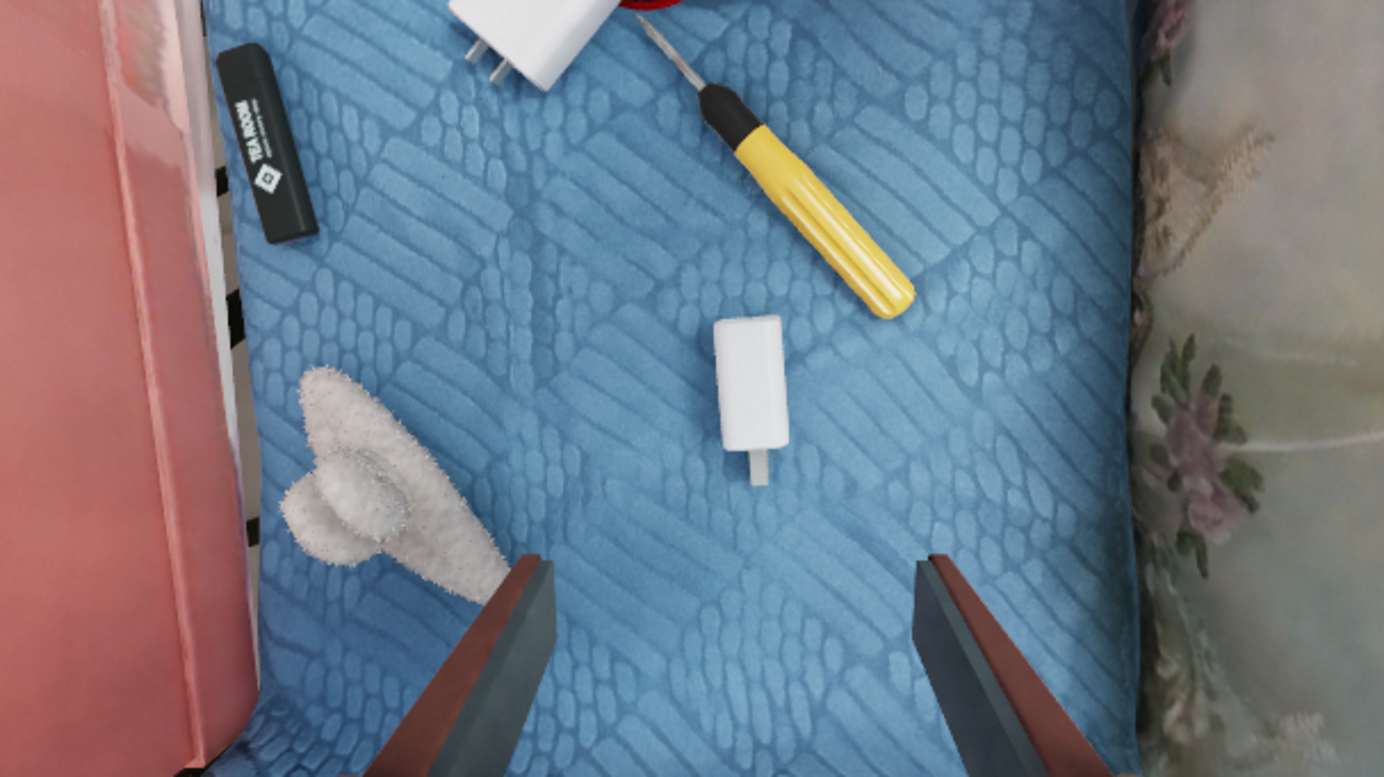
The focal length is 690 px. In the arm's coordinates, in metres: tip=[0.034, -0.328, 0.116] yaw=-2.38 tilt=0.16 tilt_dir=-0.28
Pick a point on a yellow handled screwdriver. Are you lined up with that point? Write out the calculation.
Yellow handled screwdriver: at (785, 169)
Spot straight below the gripper: (752, 468)
Gap right in the image ≈ 0.011 m
Gap up in the image ≈ 0.111 m
Image right, in the arm's axes = (cos(yaw), sin(yaw)) = (cos(-2.38), sin(-2.38)) = (-0.724, -0.690)
Image up, in the arm's axes = (-sin(yaw), cos(yaw)) = (0.690, -0.724)
Move = gap right × image right + gap up × image up = 0.011 × (-0.724, -0.690) + 0.111 × (0.690, -0.724) = (0.069, -0.088) m
Goal = tip + move = (0.034, -0.328) + (0.069, -0.088) = (0.103, -0.416) m
Distance to move = √(0.069² + (-0.088)²) = 0.112 m
Lined up (within 0.02 m)? 0.112 ≥ 0.02, so no
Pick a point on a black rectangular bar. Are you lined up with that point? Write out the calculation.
Black rectangular bar: at (283, 169)
Spot straight below the gripper: (752, 468)
Gap right in the image ≈ -0.191 m
Gap up in the image ≈ 0.114 m
Image right, in the arm's axes = (cos(yaw), sin(yaw)) = (cos(-2.38), sin(-2.38)) = (-0.724, -0.690)
Image up, in the arm's axes = (-sin(yaw), cos(yaw)) = (0.690, -0.724)
Move = gap right × image right + gap up × image up = -0.191 × (-0.724, -0.690) + 0.114 × (0.690, -0.724) = (0.217, 0.049) m
Goal = tip + move = (0.034, -0.328) + (0.217, 0.049) = (0.251, -0.279) m
Distance to move = √(0.217² + 0.049²) = 0.222 m
Lined up (within 0.02 m)? 0.222 ≥ 0.02, so no
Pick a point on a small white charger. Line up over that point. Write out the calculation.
Small white charger: at (744, 345)
Spot straight below the gripper: (752, 468)
Gap right in the image ≈ -0.003 m
Gap up in the image ≈ 0.047 m
Image right, in the arm's axes = (cos(yaw), sin(yaw)) = (cos(-2.38), sin(-2.38)) = (-0.724, -0.690)
Image up, in the arm's axes = (-sin(yaw), cos(yaw)) = (0.690, -0.724)
Move = gap right × image right + gap up × image up = -0.003 × (-0.724, -0.690) + 0.047 × (0.690, -0.724) = (0.035, -0.032) m
Goal = tip + move = (0.034, -0.328) + (0.035, -0.032) = (0.069, -0.360) m
Distance to move = √(0.035² + (-0.032)²) = 0.047 m
Lined up to begin with (within 0.02 m)? 0.047 ≥ 0.02, so no
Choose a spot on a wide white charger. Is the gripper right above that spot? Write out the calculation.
Wide white charger: at (557, 3)
Spot straight below the gripper: (752, 468)
Gap right in the image ≈ -0.073 m
Gap up in the image ≈ 0.170 m
Image right, in the arm's axes = (cos(yaw), sin(yaw)) = (cos(-2.38), sin(-2.38)) = (-0.724, -0.690)
Image up, in the arm's axes = (-sin(yaw), cos(yaw)) = (0.690, -0.724)
Move = gap right × image right + gap up × image up = -0.073 × (-0.724, -0.690) + 0.170 × (0.690, -0.724) = (0.170, -0.073) m
Goal = tip + move = (0.034, -0.328) + (0.170, -0.073) = (0.204, -0.401) m
Distance to move = √(0.170² + (-0.073)²) = 0.185 m
Lined up (within 0.02 m)? 0.185 ≥ 0.02, so no
